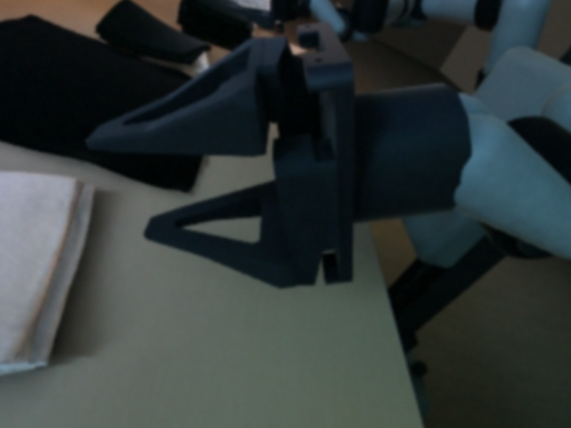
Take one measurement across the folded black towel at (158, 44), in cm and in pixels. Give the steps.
Real size ≈ 16.7 cm
Edges: (105, 13), (192, 63)
Size in pixels = √((192 − 105)² + (63 − 13)²) = 100 px
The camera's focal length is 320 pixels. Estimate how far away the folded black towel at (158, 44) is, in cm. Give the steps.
Distance from the camera = focal length × real size ÷ size in pixels = 320 × 16.7 ÷ 100 = 53.4 cm
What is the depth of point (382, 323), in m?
0.325
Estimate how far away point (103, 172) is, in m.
0.325
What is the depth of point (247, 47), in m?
0.128
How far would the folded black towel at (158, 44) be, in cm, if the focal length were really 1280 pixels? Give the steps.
Distance from the camera = focal length × real size ÷ size in pixels = 1280 × 16.7 ÷ 100 = 213.8 cm
